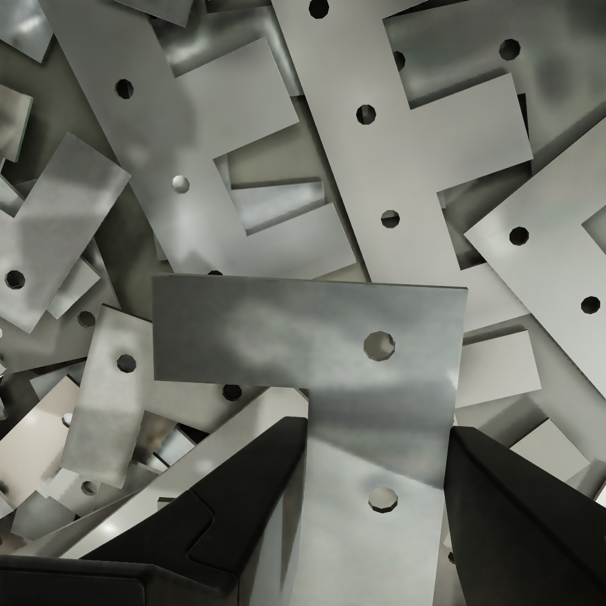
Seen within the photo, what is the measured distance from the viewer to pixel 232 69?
162 mm

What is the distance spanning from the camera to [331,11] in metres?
0.155

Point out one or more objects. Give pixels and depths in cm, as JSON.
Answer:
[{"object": "grey hinge leaf", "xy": [52, 221], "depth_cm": 15.9}]

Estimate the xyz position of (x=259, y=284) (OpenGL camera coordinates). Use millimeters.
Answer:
(-7, 3, -99)

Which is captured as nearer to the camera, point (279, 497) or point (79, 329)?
point (279, 497)

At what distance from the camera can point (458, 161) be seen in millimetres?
164

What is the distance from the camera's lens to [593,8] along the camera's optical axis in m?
0.152

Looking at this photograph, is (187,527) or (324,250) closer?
(187,527)

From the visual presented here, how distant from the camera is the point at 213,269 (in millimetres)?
181

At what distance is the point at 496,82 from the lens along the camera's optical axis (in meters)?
0.157

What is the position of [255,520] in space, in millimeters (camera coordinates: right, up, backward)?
(-5, -23, -68)

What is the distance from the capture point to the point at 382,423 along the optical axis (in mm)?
105

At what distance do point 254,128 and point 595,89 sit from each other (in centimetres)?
8.4

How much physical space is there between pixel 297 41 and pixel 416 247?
60 mm

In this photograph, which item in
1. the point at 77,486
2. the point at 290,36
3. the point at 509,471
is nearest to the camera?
the point at 509,471

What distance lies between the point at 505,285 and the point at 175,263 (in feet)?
0.297

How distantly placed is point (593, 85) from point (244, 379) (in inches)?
4.57

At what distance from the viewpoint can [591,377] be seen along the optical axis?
17.8 centimetres
